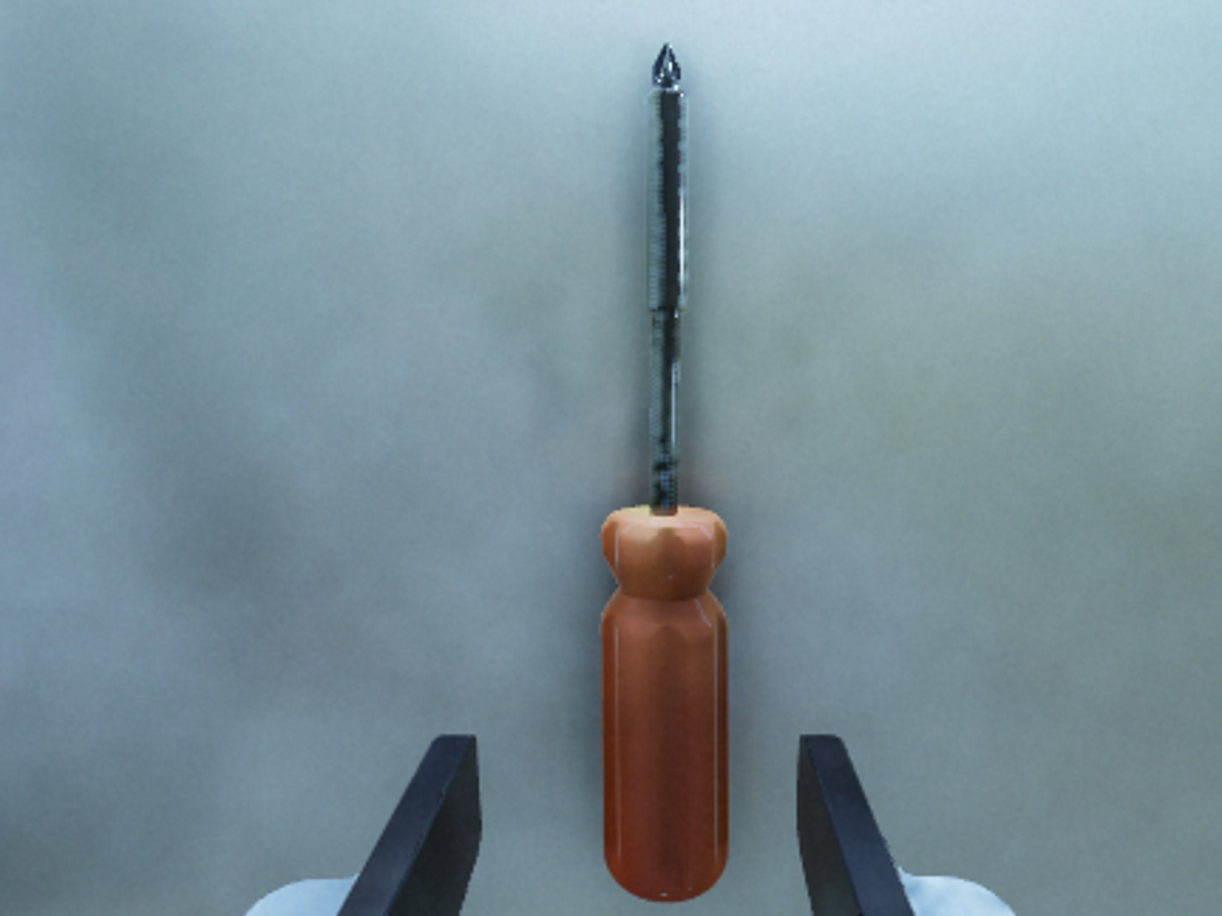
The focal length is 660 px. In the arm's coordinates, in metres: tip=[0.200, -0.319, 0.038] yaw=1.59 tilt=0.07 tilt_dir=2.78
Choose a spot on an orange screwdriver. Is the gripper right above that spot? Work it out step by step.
Orange screwdriver: pixel (659, 735)
Going straight down, the gripper lands at: (640, 696)
Offset right in the image: about 0.004 m
Offset up in the image: about -0.009 m
Image right, in the arm's axes = (cos(yaw), sin(yaw)) = (cos(1.59), sin(1.59)) = (-0.019, 1.000)
Image up, in the arm's axes = (-sin(yaw), cos(yaw)) = (-1.000, -0.019)
Move = offset right * image right + offset up * image up = 0.004 * (-0.019, 1.000) + (-0.009) * (-1.000, -0.019) = (0.009, 0.004) m
Goal = tip + move = (0.200, -0.319) + (0.009, 0.004) = (0.209, -0.315) m
Distance to move = sqrt(0.009^2 + 0.004^2) = 0.010 m
Lined up (within 0.02 m)? 0.010 < 0.02, so yes
